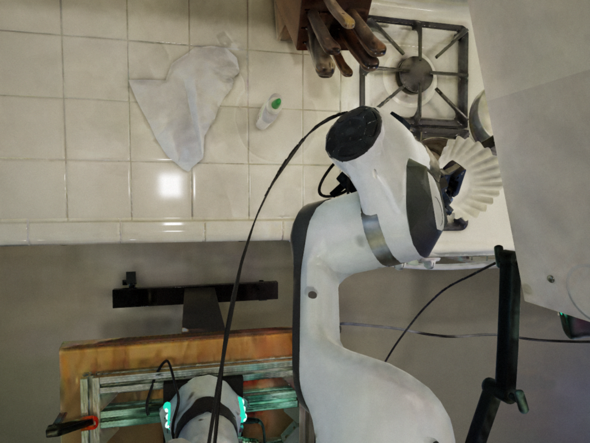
distance from the crumpled white sheet seen at (182, 121) to the grate seen at (463, 34) is roughly 63.7 cm
When the white glue bottle seen at (262, 122) and the grate seen at (463, 34) are compared by camera distance, the farther is the grate.
The depth of the surface at (61, 59) is 76.1 cm.
Judging by eye, the surface at (422, 400) is 32.3 cm from the camera.
The estimated depth of the surface at (345, 125) from the camera is 46.8 cm.
Seen from the camera, the crumpled white sheet seen at (182, 121) lies further off than the knife seen at (331, 45) by about 21.6 cm.
